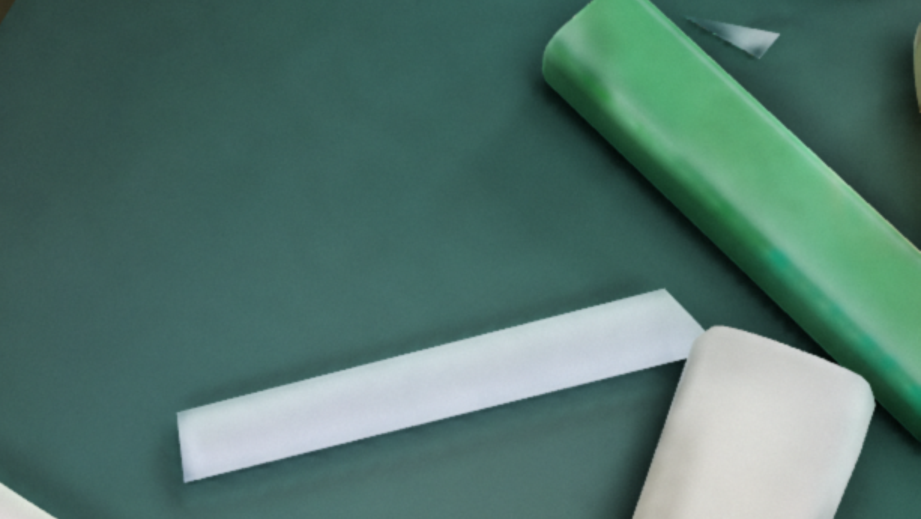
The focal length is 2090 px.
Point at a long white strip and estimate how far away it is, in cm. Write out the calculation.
Pixel: (203, 441)
Edge pixels: (180, 447), (693, 318)
Apparent size = sqrt((693 - 180)**2 + (447 - 318)**2) = 529 px
Physical size ~ 9.6 cm
Depth = focal length * physical size / apparent size = 2090 * 9.6 / 529 = 37.9 cm
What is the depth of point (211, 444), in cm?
37.9
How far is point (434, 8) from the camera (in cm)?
40.4
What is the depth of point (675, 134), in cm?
37.6
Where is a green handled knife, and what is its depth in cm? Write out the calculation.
Pixel: (815, 239)
Edge pixels: (724, 252), (816, 156)
Apparent size = sqrt((816 - 724)**2 + (252 - 156)**2) = 133 px
Physical size ~ 2.4 cm
Depth = focal length * physical size / apparent size = 2090 * 2.4 / 133 = 37.7 cm
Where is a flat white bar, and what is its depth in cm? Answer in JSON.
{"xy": [806, 418], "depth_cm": 35.4}
